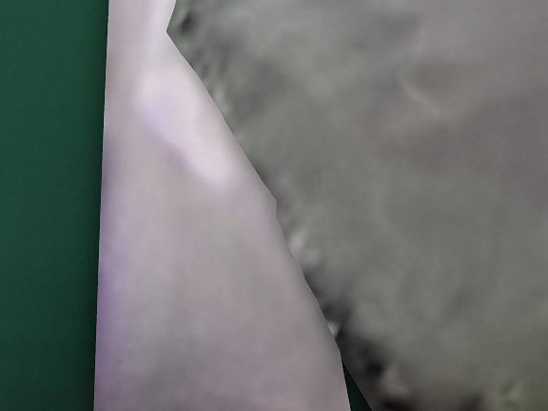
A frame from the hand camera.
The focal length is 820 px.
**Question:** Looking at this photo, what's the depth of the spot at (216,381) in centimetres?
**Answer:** 10.5

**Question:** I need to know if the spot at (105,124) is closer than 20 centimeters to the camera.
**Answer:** yes

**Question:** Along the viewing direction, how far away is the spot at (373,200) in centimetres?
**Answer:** 10.0

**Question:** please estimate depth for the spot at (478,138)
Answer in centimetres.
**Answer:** 9.6

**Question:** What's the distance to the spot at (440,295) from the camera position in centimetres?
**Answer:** 10.1

